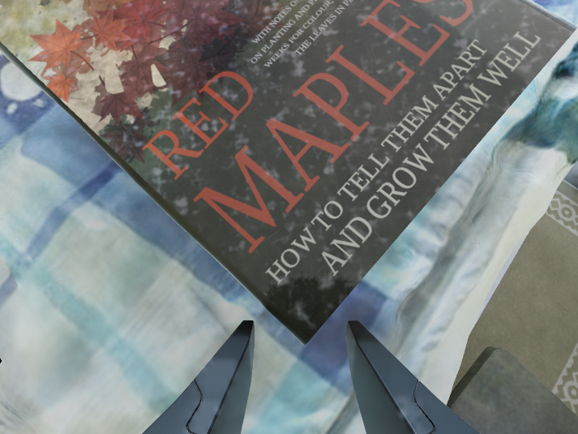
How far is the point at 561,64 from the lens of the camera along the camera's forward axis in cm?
22.3

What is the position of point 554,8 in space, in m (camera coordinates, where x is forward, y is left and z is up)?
(0.227, -0.199, 0.155)

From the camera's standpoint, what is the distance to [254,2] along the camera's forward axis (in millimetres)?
128

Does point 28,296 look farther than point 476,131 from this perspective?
Yes

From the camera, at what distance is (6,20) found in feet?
0.445

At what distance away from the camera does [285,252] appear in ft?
0.349

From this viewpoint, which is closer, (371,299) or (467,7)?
(467,7)

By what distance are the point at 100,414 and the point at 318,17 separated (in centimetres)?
23.0

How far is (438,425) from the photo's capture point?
2.65 inches

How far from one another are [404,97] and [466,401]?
0.409m

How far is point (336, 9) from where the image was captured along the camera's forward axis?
12.5 centimetres

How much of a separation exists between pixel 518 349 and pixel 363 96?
1385 millimetres

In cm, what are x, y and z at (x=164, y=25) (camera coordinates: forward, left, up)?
(12.9, 5.4, 8.2)

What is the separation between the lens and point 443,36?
0.392 feet

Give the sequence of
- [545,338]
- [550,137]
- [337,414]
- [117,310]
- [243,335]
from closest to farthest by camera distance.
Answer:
[243,335]
[337,414]
[117,310]
[550,137]
[545,338]

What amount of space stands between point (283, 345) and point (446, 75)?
154 millimetres

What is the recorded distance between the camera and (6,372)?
176 millimetres

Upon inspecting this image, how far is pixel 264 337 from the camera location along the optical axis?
17.3 centimetres

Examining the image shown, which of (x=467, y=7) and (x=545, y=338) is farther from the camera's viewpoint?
(x=545, y=338)

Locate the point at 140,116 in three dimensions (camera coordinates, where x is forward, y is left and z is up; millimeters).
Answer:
(121, 60, 41)

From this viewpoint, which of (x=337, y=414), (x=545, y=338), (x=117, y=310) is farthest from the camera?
(x=545, y=338)

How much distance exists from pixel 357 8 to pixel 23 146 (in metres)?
0.228

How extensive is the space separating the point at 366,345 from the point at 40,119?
273 millimetres
